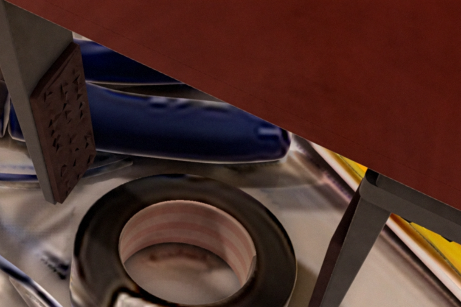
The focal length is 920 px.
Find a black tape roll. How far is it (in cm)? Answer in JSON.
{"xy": [198, 214], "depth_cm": 28.1}
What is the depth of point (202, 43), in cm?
14.7
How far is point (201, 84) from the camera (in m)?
0.156
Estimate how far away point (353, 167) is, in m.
0.310
